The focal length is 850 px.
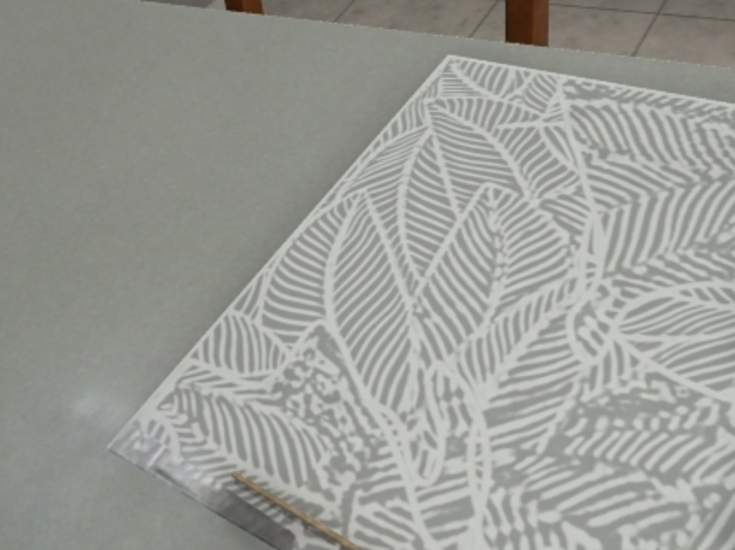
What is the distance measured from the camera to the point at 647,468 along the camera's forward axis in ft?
1.010

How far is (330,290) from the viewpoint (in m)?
0.405

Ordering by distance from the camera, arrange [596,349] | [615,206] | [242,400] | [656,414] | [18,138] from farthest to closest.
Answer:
[18,138]
[615,206]
[242,400]
[596,349]
[656,414]

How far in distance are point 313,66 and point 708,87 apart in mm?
235

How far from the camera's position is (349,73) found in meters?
0.528

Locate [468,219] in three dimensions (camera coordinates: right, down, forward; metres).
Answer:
(0.049, -0.027, 0.417)

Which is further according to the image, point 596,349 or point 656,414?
point 596,349

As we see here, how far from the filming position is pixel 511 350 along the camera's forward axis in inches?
14.07

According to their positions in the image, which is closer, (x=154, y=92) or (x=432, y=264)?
(x=432, y=264)

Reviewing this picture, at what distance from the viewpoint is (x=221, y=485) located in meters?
0.344

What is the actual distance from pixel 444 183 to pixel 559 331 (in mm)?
115

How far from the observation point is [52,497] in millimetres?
360

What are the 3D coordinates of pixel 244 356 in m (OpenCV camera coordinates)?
(-0.057, 0.038, 0.389)

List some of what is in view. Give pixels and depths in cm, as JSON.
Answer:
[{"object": "bamboo skewer", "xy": [335, 537], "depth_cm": 31.1}]

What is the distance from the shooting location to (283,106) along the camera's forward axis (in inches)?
20.49

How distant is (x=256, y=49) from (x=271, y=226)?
0.179m

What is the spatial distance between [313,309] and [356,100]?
0.162 meters

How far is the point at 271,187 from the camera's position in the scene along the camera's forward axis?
470 mm
